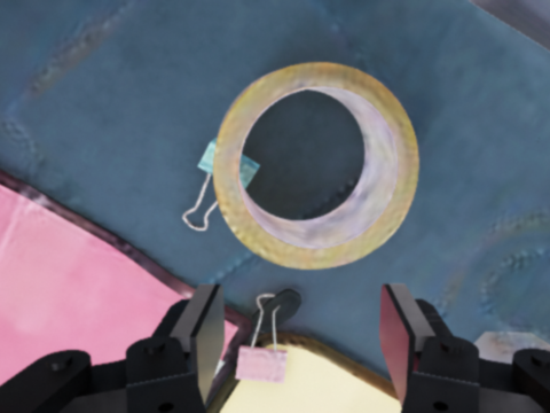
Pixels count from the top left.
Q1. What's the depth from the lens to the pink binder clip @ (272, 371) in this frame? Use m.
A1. Approximately 0.308 m.

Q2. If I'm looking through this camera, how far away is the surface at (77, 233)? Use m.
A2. Approximately 0.305 m.

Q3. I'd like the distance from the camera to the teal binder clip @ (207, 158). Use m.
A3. Approximately 0.284 m.

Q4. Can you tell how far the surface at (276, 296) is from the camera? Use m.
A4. Approximately 0.307 m.

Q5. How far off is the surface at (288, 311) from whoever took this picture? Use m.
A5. Approximately 0.309 m.

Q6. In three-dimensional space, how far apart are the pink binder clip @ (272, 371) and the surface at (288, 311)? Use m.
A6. Approximately 0.039 m.

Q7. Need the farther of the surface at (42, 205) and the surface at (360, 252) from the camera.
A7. The surface at (42, 205).

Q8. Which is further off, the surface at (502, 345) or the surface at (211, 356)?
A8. The surface at (502, 345).

